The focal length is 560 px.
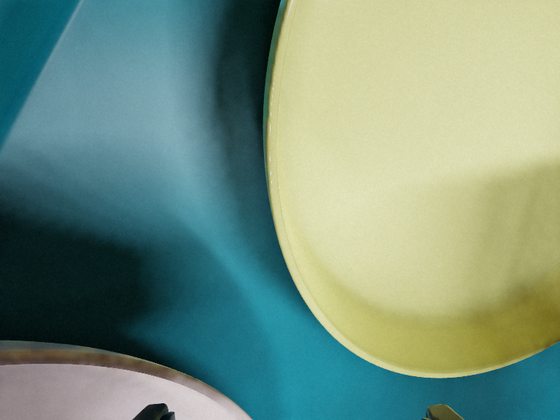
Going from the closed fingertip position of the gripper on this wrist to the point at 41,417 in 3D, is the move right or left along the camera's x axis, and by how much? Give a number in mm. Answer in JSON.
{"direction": "left", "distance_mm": 51}

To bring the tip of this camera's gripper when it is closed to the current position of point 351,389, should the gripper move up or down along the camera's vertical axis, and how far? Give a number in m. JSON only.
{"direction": "down", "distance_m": 0.021}

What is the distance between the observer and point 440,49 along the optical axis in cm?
14.7

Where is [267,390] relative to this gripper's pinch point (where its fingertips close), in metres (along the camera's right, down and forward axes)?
(-0.006, 0.015, 0.072)

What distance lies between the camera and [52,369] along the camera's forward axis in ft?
0.37

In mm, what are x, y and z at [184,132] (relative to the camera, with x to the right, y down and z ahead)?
(-22, -18, 131)

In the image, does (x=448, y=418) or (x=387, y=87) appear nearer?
(x=448, y=418)

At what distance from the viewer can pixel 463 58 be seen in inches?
5.96

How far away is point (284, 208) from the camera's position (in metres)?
0.14

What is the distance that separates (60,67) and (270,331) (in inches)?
3.49

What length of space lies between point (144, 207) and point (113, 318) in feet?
0.09

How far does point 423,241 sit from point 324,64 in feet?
0.23

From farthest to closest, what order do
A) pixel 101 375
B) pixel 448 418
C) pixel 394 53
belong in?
pixel 394 53 → pixel 101 375 → pixel 448 418

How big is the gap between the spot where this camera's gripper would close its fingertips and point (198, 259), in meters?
0.06

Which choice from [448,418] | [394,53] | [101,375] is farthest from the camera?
[394,53]

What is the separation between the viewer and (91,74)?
11.7 cm

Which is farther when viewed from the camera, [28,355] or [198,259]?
[198,259]

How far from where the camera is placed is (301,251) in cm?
14.8

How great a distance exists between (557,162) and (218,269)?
0.12 metres

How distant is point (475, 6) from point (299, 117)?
2.18 inches

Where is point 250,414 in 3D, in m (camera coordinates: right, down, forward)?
(-0.009, 0.059, 0.164)

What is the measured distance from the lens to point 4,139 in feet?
0.36

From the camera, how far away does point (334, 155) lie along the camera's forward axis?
0.15 meters

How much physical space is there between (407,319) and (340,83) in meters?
0.09

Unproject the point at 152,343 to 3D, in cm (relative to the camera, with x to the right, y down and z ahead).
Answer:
(-3.2, 3.3, 14.1)

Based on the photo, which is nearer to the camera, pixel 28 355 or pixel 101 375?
pixel 28 355

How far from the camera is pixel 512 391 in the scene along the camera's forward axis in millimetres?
238
